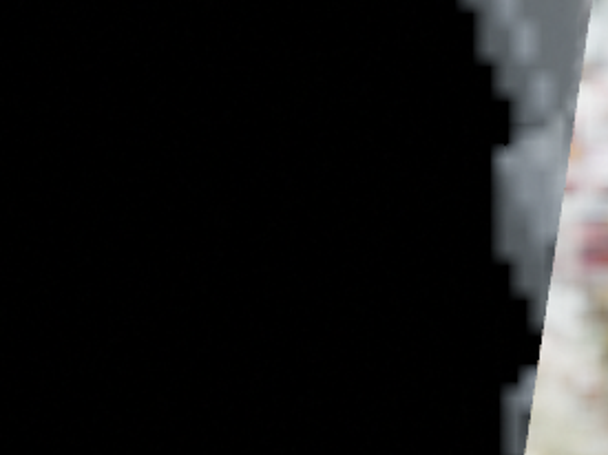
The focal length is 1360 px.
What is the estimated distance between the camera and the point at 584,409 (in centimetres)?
279.4

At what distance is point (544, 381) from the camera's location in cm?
284.4

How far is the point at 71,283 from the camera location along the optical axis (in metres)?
1.76

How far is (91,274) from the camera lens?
70.30 inches

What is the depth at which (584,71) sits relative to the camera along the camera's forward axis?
257.4 centimetres

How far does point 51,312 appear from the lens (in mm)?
1752

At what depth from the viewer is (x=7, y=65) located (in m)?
1.64
